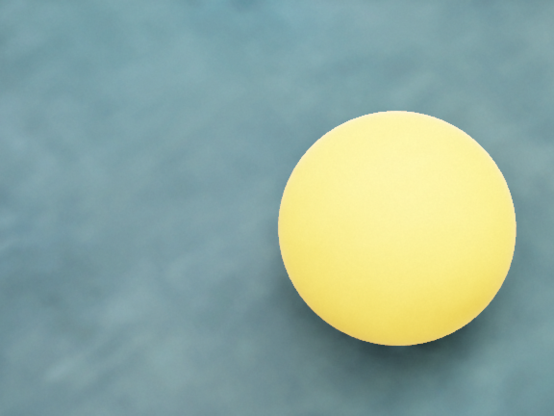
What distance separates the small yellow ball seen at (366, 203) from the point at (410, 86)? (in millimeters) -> About 78 mm.
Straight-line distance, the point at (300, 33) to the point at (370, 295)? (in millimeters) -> About 99 mm.
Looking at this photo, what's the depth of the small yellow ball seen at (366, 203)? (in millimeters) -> About 322 mm.
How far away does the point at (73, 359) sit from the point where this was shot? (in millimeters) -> About 357 mm.
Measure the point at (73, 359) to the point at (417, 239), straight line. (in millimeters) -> About 85 mm.
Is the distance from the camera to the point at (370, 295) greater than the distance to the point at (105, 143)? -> No.
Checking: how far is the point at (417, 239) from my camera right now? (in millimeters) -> About 321 mm.
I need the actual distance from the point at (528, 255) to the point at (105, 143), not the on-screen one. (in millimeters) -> About 102 mm.
